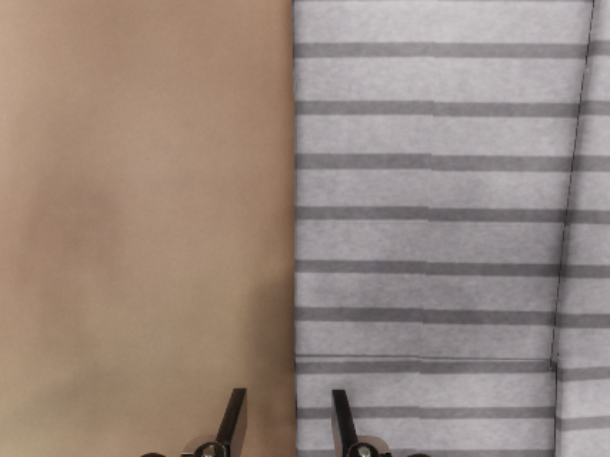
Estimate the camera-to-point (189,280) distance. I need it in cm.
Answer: 17 cm.
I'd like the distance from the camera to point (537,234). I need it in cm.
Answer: 16 cm.
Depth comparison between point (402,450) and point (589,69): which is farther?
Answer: Point (402,450).
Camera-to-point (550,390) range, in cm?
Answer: 17 cm.
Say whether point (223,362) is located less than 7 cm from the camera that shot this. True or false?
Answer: False.
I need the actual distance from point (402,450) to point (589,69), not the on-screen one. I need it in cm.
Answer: 22 cm.
